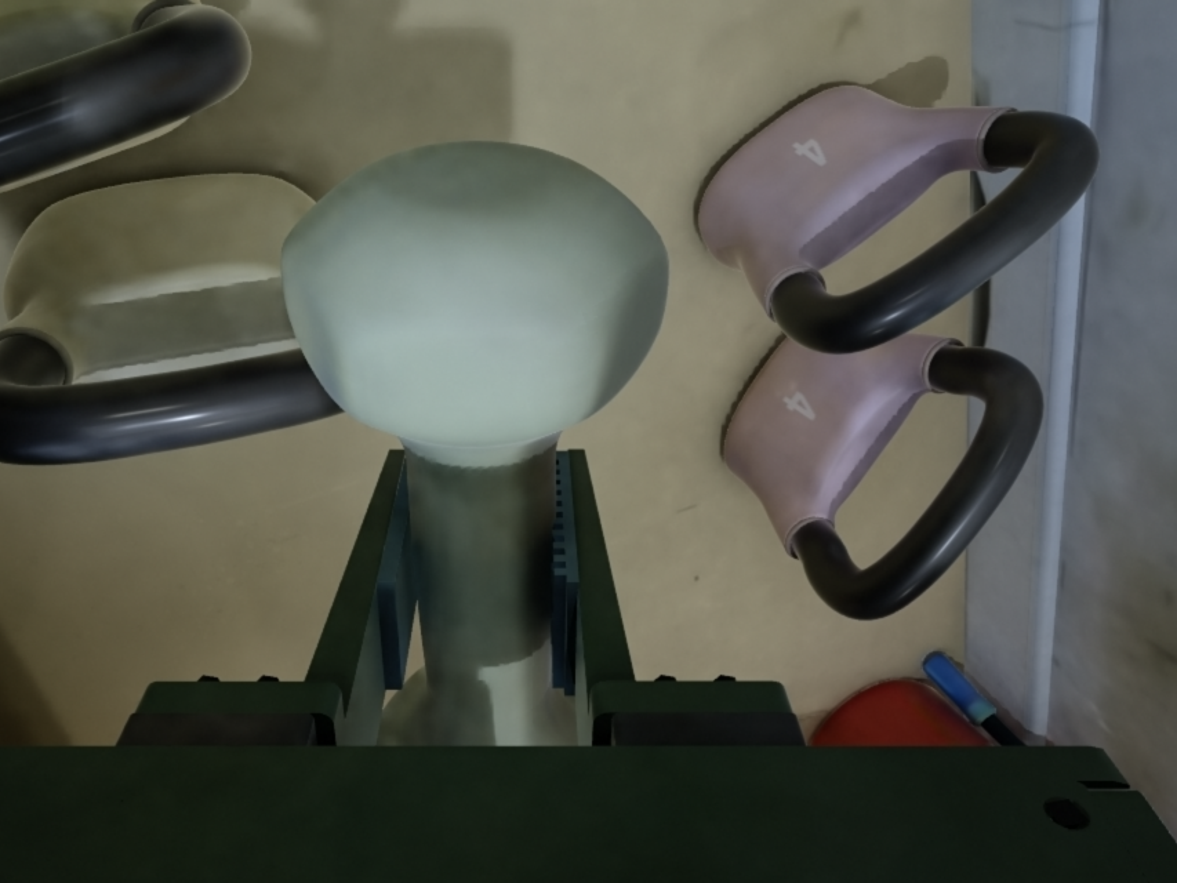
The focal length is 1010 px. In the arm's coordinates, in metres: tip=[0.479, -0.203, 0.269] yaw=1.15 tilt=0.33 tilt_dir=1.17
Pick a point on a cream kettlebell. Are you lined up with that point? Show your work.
Cream kettlebell: pixel (144, 345)
Spot straight below the gripper: (298, 193)
Offset right in the picture ≈ -0.073 m
Offset up in the picture ≈ -0.037 m
Picture right, in the arm's axes = (cos(yaw), sin(yaw)) = (cos(1.15), sin(1.15)) = (0.408, 0.913)
Picture up, in the arm's axes = (-sin(yaw), cos(yaw)) = (-0.913, 0.408)
Move = offset right × picture right + offset up × picture up = -0.073 × (0.408, 0.913) + (-0.037) × (-0.913, 0.408) = (0.004, -0.082) m
Target = tip + move = (0.479, -0.203) + (0.004, -0.082) = (0.483, -0.285) m
Length of the move = √(0.004² + (-0.082)²) = 0.082 m
Lined up (within 0.02 m)? 0.082 ≥ 0.02, so no
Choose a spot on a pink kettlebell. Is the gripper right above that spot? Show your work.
Pink kettlebell: pixel (800, 442)
Spot straight below the gripper: (298, 193)
Offset right in the picture ≈ 0.265 m
Offset up in the picture ≈ -0.157 m
Picture right, in the arm's axes = (cos(yaw), sin(yaw)) = (cos(1.15), sin(1.15)) = (0.408, 0.913)
Picture up, in the arm's axes = (-sin(yaw), cos(yaw)) = (-0.913, 0.408)
Move = offset right × picture right + offset up × picture up = 0.265 × (0.408, 0.913) + (-0.157) × (-0.913, 0.408) = (0.251, 0.178) m
Target = tip + move = (0.479, -0.203) + (0.251, 0.178) = (0.730, -0.025) m
Length of the move = √(0.251² + 0.178²) = 0.308 m
Lined up (within 0.02 m)? 0.308 ≥ 0.02, so no
